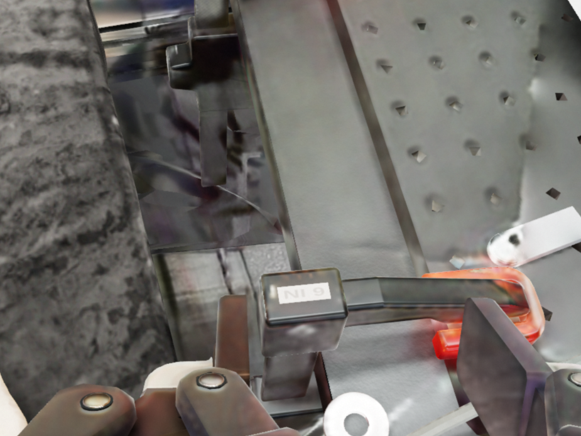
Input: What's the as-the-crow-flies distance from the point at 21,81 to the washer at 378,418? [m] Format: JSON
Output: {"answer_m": 0.231}
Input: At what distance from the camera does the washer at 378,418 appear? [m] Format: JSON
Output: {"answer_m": 0.240}
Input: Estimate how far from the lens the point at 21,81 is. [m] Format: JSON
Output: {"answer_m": 0.340}
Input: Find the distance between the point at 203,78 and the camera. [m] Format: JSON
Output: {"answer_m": 0.427}
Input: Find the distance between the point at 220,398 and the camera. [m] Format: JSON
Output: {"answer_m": 0.114}
